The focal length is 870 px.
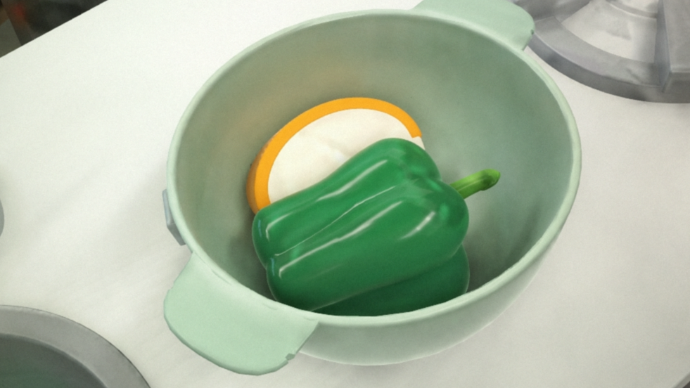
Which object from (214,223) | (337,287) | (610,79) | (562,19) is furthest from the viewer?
(562,19)

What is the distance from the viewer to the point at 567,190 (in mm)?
232

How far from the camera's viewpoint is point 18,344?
31.2cm

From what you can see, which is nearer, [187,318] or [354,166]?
[187,318]

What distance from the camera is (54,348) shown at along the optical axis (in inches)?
11.97

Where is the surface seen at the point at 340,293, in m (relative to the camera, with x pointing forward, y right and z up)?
(0.242, -0.001, -0.028)

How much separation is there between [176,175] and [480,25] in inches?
4.24

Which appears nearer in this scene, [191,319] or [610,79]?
[191,319]

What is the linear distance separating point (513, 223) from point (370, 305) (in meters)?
0.058

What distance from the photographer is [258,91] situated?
0.289 metres

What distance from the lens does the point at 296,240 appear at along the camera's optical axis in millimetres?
244

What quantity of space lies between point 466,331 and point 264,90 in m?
0.111

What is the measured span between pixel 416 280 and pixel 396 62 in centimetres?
8.7

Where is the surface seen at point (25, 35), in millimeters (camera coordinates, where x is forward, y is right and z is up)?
(1636, -605, 300)

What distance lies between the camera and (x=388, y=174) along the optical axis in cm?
24.4

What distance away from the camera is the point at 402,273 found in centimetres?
24.0

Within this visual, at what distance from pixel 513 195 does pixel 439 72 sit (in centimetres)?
5.0

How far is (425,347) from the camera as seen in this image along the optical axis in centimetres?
22.8

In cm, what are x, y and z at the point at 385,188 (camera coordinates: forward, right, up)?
(24.3, 1.1, 0.1)

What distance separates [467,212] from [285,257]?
5.3cm

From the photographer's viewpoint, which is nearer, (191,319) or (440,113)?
(191,319)

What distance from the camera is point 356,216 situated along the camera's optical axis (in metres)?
0.241

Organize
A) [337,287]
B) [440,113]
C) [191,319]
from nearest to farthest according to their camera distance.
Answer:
[191,319], [337,287], [440,113]
